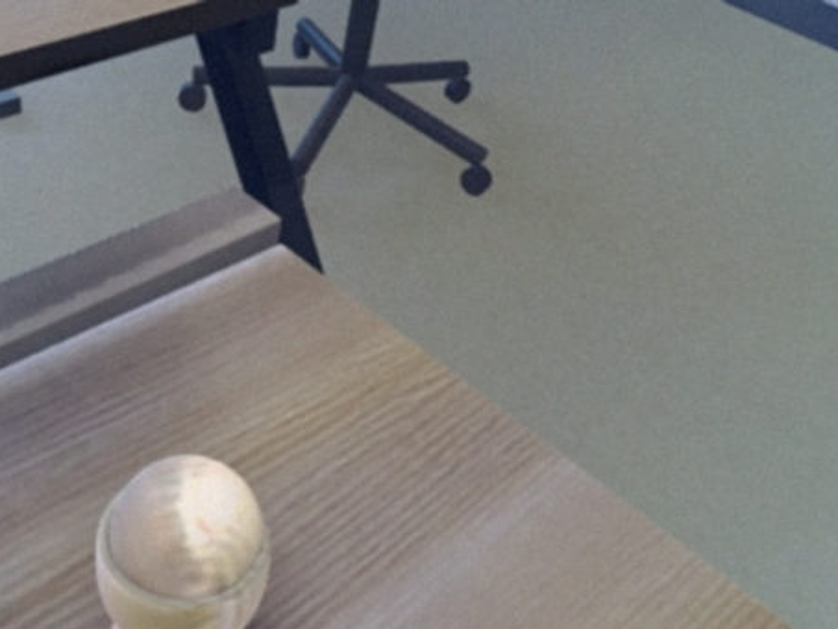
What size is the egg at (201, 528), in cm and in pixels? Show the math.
Actual span ≈ 4.1 cm
Edges: (111, 528), (262, 528)
Span in the image = 262 - 111 = 151 px
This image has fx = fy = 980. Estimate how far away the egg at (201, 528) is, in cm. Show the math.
Depth = focal length · actual span / span in the image = 980 · 4.1 / 151 = 26.6 cm
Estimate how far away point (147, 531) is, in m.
0.255
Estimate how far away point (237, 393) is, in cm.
39.9
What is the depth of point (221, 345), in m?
0.419
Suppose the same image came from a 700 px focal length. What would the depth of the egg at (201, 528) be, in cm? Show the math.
Depth = focal length · actual span / span in the image = 700 · 4.1 / 151 = 19.0 cm
